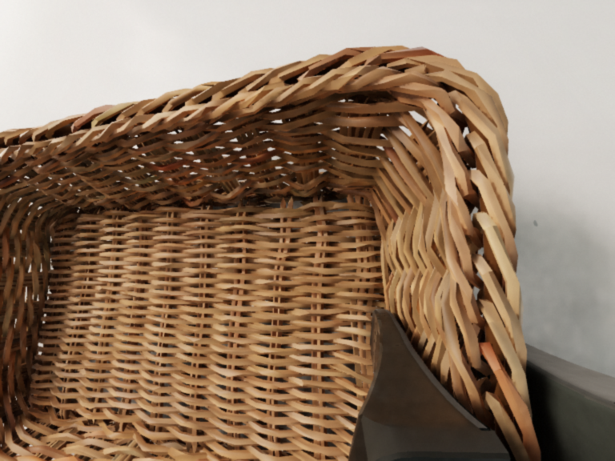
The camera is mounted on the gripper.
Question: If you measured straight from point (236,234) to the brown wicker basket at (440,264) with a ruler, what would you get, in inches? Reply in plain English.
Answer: Between point (236,234) and the brown wicker basket at (440,264), the distance is 4.1 in.

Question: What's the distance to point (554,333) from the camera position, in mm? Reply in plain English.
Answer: The camera sees point (554,333) at a depth of 114 mm.

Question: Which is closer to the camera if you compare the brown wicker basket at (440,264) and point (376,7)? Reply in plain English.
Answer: Of point (376,7) and the brown wicker basket at (440,264), the one nearer the lens is the brown wicker basket at (440,264).

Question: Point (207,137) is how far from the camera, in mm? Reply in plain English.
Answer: Point (207,137) appears at a camera distance of 115 mm.

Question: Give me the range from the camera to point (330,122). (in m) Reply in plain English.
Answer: The range from the camera to point (330,122) is 0.099 m.

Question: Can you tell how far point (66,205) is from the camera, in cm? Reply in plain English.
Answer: Point (66,205) lies at roughly 18.8 cm from the camera.

